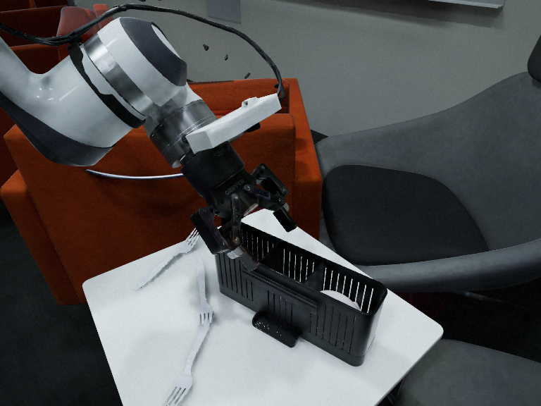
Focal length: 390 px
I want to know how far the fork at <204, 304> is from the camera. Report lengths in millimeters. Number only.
613
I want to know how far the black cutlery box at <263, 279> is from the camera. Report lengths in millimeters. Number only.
534
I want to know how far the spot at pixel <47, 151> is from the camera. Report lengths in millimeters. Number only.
396
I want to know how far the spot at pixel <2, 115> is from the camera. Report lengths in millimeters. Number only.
1555
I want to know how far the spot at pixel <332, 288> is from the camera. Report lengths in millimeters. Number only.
556
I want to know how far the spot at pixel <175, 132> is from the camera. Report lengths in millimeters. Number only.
474
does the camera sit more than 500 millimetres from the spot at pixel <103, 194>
yes
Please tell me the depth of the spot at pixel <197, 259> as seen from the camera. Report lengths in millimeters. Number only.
701
